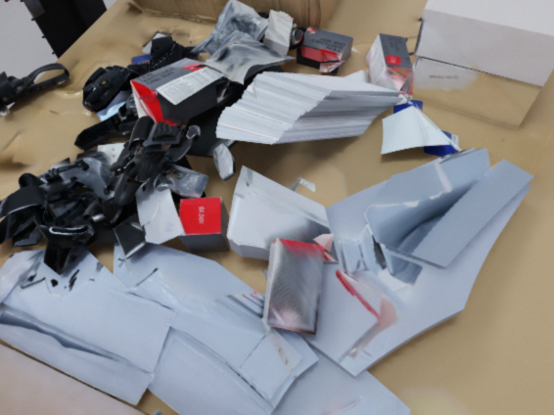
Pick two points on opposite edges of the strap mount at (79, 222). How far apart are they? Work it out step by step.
Physical size ~ 9.6 cm
Edges: (37, 225), (115, 221)
Size in pixels = sqrt((115 - 37)**2 + (225 - 221)**2) = 78 px
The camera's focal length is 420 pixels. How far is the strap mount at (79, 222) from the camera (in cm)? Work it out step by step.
Depth = focal length * physical size / size in pixels = 420 * 9.6 / 78 = 51.7 cm
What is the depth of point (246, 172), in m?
0.537
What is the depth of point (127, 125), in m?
0.678
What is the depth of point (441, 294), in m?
0.470
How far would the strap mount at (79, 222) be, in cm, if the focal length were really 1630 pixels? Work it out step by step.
Depth = focal length * physical size / size in pixels = 1630 * 9.6 / 78 = 200.6 cm
